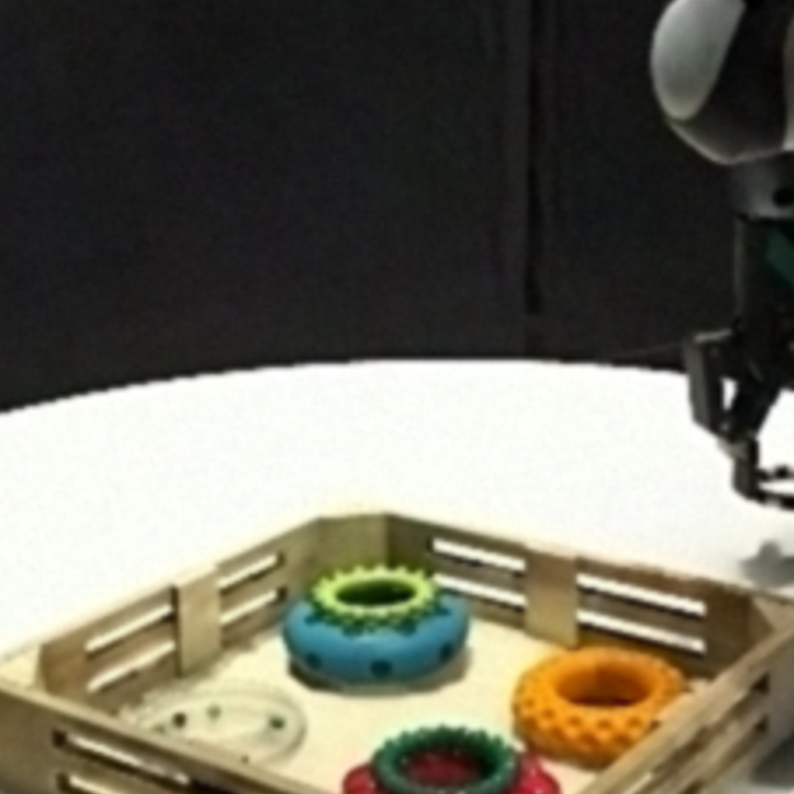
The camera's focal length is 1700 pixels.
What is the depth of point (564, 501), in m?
1.140
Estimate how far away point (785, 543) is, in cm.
106.1
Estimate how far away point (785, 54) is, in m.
0.818
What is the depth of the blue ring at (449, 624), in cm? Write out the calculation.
Actual size ≈ 9.3 cm
Opposite edges: (286, 643), (468, 634)
Size in the image = √((468 - 286)² + (643 - 634)²) = 182 px
Depth = focal length × actual size / size in the image = 1700 × 9.3 / 182 = 86.9 cm
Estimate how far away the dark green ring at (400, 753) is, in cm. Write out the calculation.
Actual size ≈ 6.2 cm
Opposite edges: (371, 771), (520, 771)
Size in the image = 520 - 371 = 149 px
Depth = focal length × actual size / size in the image = 1700 × 6.2 / 149 = 70.7 cm
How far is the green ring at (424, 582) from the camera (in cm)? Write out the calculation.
Actual size ≈ 6.7 cm
Opposite edges: (311, 599), (440, 599)
Size in the image = 440 - 311 = 129 px
Depth = focal length × actual size / size in the image = 1700 × 6.7 / 129 = 88.3 cm
